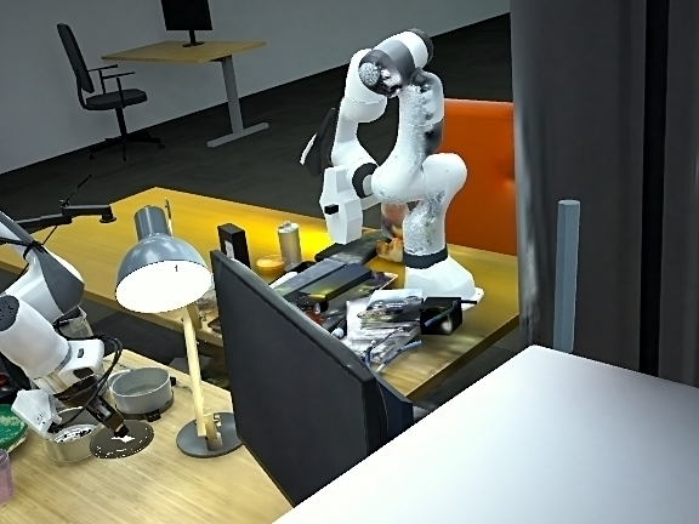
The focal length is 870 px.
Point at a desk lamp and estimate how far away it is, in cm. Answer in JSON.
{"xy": [160, 261], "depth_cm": 134.5}
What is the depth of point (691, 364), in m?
1.26
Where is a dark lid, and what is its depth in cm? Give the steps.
Position in the image: (137, 433)
Opposite edges: (89, 450), (152, 429)
Apparent span = √((152 - 89)² + (450 - 429)²) = 66 px
Real span ≈ 11.9 cm
Distance = focal length · real span / apparent span = 870 · 11.9 / 66 = 156.9 cm
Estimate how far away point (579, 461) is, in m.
0.59
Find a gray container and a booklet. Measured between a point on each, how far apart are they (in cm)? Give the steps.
Gray container: at (153, 377), depth ≈ 190.7 cm
Booklet: at (390, 300), depth ≈ 225.7 cm
Gap in the image plane ≈ 56.9 cm
Depth gap = 225.7 - 190.7 = 35.0 cm
Straight-line distance = √(gap in the image plane² + depth gap²) = √(56.9² + 35.0²) = 66.8 cm
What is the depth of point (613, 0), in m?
0.88
